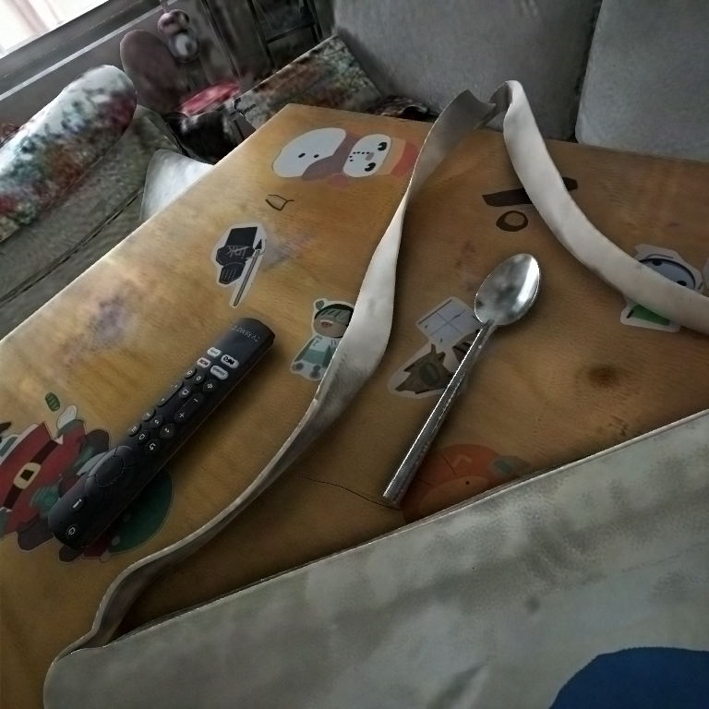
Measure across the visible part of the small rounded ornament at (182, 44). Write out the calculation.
Real span ≈ 11.4 cm
Endpoints: (170, 52), (197, 36)
Apparent span = √((197 − 170)² + (52 − 36)²) = 31 px
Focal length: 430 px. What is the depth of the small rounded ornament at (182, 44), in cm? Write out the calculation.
Depth = focal length × real span / apparent span = 430 × 11.4 / 31 = 158.1 cm
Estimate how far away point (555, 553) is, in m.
0.171
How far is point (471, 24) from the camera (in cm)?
110.7
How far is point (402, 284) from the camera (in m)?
0.280
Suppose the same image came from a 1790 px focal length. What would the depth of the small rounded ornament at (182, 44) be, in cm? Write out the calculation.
Depth = focal length × real span / apparent span = 1790 × 11.4 / 31 = 658.3 cm
